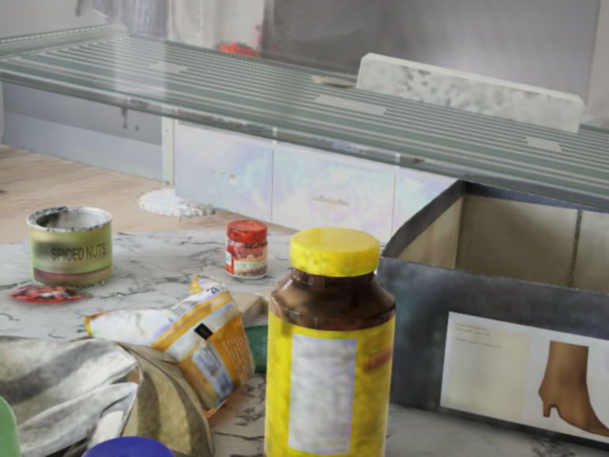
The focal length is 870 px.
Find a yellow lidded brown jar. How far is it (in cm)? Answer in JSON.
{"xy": [330, 334], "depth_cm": 51.6}
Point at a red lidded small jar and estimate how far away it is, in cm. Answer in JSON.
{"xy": [239, 263], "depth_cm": 92.0}
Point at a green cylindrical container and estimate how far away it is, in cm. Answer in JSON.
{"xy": [55, 256], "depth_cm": 86.6}
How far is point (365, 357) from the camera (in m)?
0.526
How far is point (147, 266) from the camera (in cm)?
95.2
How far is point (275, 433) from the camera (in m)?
0.554
